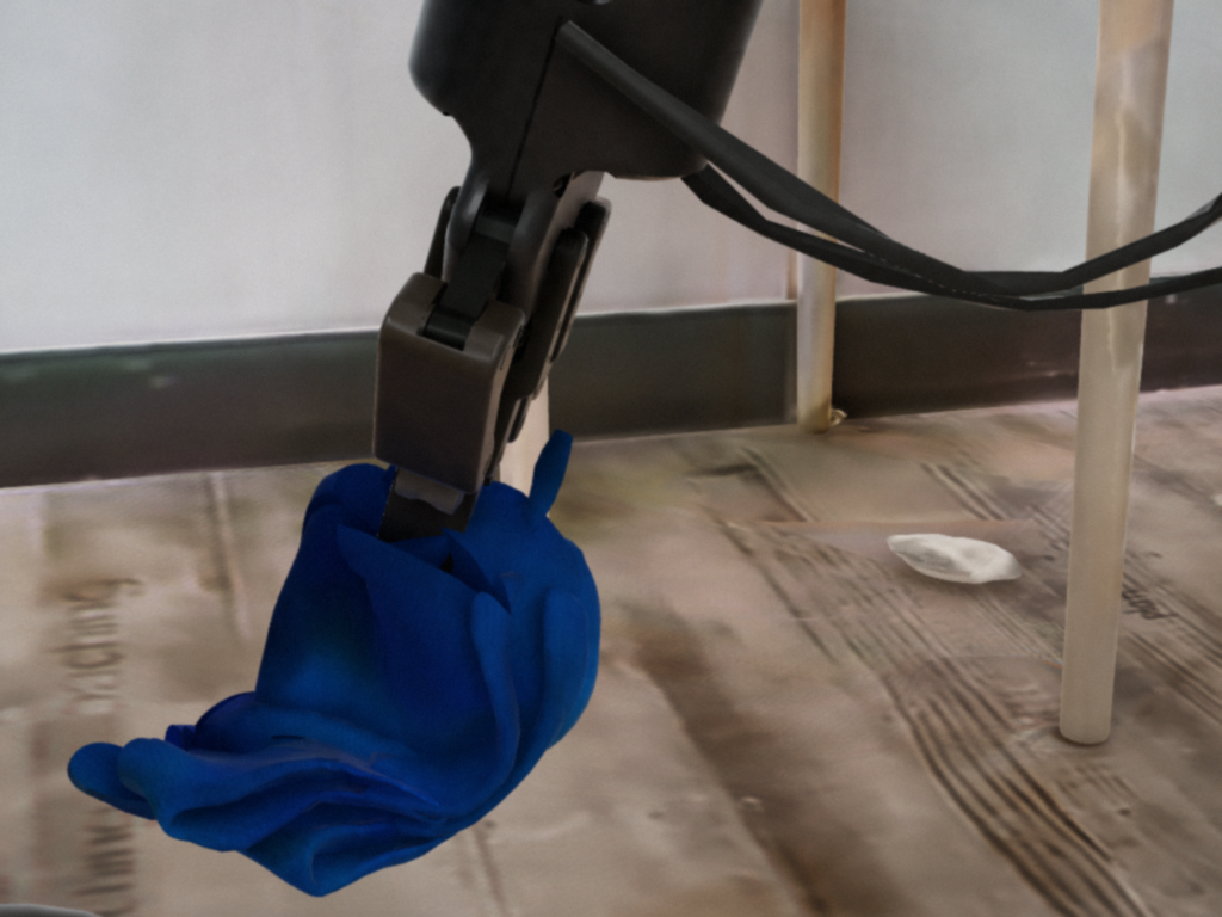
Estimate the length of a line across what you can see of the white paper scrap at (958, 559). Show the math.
Actual size ≈ 7.2 cm
Edge pixels: (890, 549), (1020, 568)
Size in the image = √((1020 − 890)² + (568 − 549)²) = 131 px
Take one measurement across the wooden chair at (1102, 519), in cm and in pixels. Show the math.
Actual size ≈ 2.4 cm
Edge pixels: (1071, 517), (1127, 522)
Size in the image = √((1127 − 1071)² + (522 − 517)²) = 56 px
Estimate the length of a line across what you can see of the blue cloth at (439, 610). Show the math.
Actual size ≈ 12.9 cm
Edge pixels: (222, 852), (565, 472)
Size in the image = √((565 − 222)² + (852 − 472)²) = 512 px
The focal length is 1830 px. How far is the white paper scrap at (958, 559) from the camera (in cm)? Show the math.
Depth = focal length × actual size / size in the image = 1830 × 7.2 / 131 = 100.6 cm
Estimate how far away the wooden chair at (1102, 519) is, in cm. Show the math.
Depth = focal length × actual size / size in the image = 1830 × 2.4 / 56 = 78.4 cm
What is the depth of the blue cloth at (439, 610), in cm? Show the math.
Depth = focal length × actual size / size in the image = 1830 × 12.9 / 512 = 46.1 cm
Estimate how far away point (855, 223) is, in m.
0.376
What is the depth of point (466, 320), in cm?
39.6
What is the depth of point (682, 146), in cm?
41.3
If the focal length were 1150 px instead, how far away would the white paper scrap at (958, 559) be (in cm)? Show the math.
Depth = focal length × actual size / size in the image = 1150 × 7.2 / 131 = 63.2 cm
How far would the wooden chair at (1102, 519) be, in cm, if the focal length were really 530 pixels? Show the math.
Depth = focal length × actual size / size in the image = 530 × 2.4 / 56 = 22.7 cm
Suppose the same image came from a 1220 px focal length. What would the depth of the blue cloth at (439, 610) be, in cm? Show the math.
Depth = focal length × actual size / size in the image = 1220 × 12.9 / 512 = 30.7 cm
